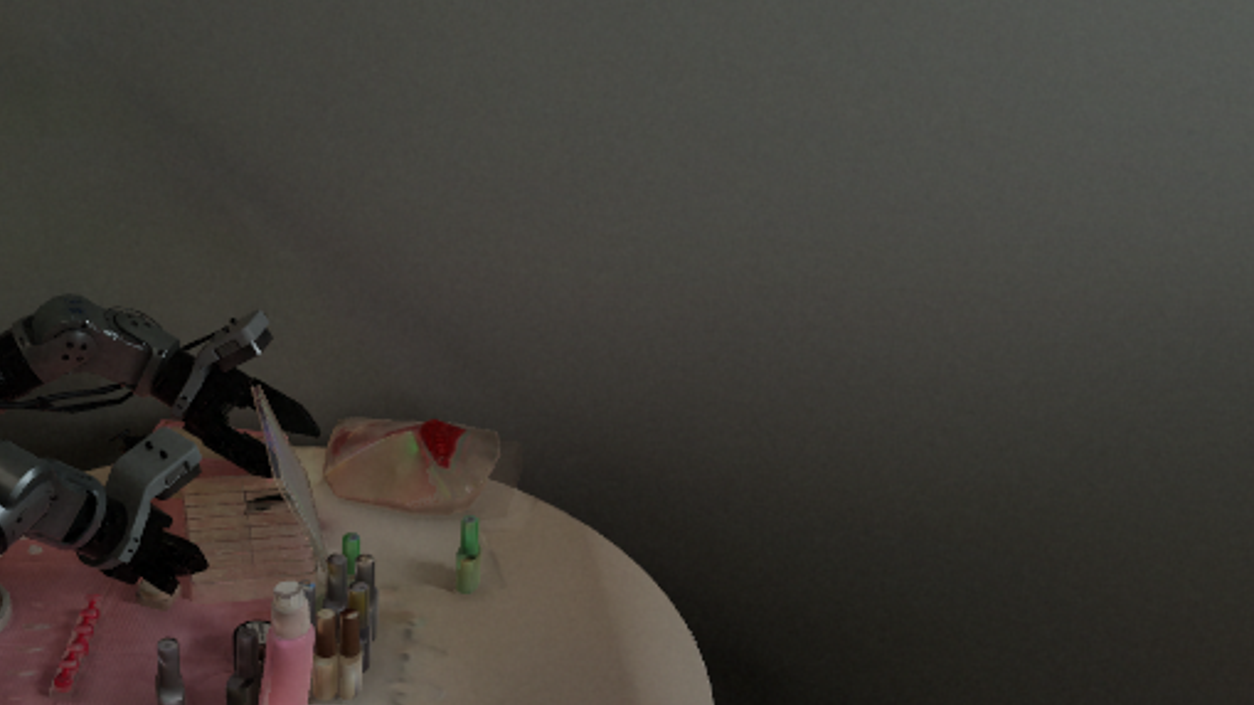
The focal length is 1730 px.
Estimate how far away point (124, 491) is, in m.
1.34
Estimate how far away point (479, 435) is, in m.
1.60
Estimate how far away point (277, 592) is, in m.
1.24
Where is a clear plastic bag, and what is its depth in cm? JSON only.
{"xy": [449, 462], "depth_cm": 155.4}
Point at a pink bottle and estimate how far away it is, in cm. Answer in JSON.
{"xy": [294, 679], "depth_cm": 126.6}
